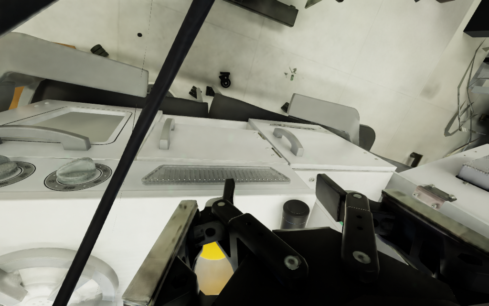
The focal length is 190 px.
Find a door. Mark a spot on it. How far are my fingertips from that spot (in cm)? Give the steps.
Where the fingertips would meet: at (274, 182), depth: about 17.2 cm
Door: at (192, 138), depth: about 36.8 cm
Forward = object depth - fingertip depth = 36.8 - 17.2 = 19.6 cm
Right of the fingertips: about -12.5 cm
Down from the fingertips: about -5.3 cm
Total distance = sqrt(forward^2 + right^2 + down^2) = sqrt(19.6^2 + (-12.5)^2 + (-5.3)^2) = 23.8 cm
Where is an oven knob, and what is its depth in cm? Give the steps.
Position in the image: (84, 171)
Edges: (72, 160), (79, 182)
Apparent size = sqrt((79 - 72)^2 + (182 - 160)^2) = 23 px
Actual size: about 2.6 cm
Distance = focal length * actual size / apparent size = 190 * 2.6 / 23 = 21.5 cm
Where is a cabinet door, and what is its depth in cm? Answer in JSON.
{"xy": [323, 144], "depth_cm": 46.9}
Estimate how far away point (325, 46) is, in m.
1.049
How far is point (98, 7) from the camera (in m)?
0.770
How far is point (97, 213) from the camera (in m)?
0.090
